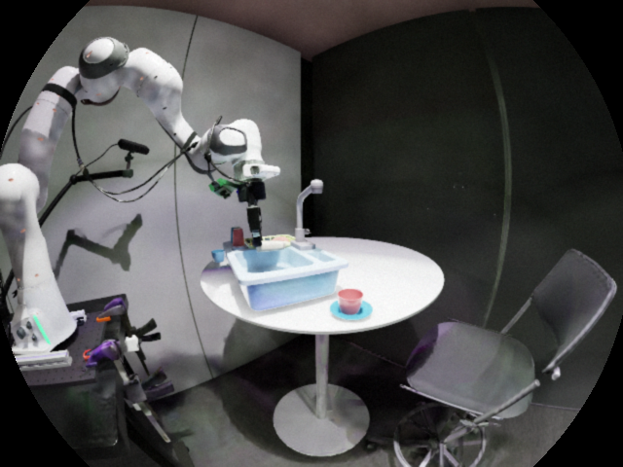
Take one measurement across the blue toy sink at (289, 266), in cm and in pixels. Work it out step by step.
True size ≈ 25.5 cm
Endpoints: (228, 262), (332, 270)
Apparent size = sqrt((332 - 228)^2 + (270 - 262)^2) = 104 px
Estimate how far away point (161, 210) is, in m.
1.019
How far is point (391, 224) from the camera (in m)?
1.402
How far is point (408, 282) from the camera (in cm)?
61.9
